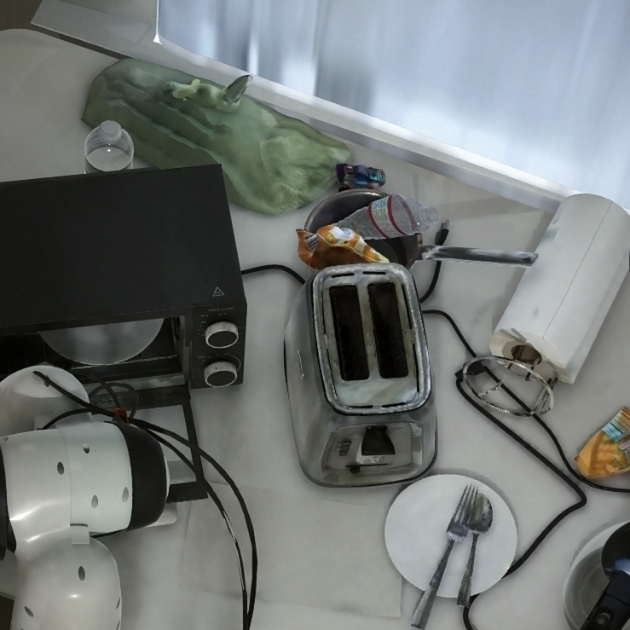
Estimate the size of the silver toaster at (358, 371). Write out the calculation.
True size: about 28.9 cm
Edges: (346, 265), (373, 487)
Apparent size = sqrt((373 - 346)^2 + (487 - 265)^2) = 224 px
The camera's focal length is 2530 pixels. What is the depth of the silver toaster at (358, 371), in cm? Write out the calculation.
Depth = focal length * true size / apparent size = 2530 * 28.9 / 224 = 326.4 cm
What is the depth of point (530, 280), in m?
3.339
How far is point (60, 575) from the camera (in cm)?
247.4
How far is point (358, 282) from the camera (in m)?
3.211
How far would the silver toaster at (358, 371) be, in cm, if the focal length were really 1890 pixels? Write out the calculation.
Depth = focal length * true size / apparent size = 1890 * 28.9 / 224 = 243.8 cm
